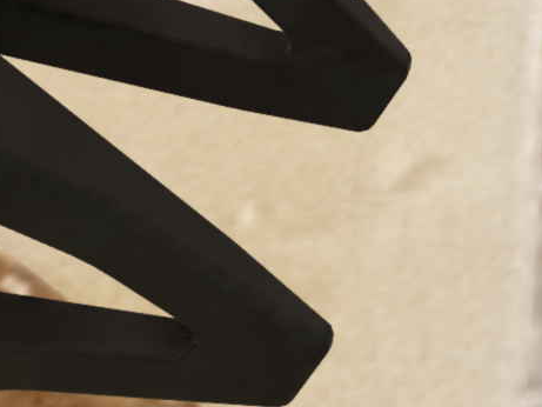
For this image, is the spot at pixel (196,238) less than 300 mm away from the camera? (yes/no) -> no
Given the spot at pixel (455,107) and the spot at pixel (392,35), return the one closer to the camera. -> the spot at pixel (392,35)
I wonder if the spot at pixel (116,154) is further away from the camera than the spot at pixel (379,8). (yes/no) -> no
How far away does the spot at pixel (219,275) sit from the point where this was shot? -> ~420 mm
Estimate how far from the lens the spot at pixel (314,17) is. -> ~459 mm
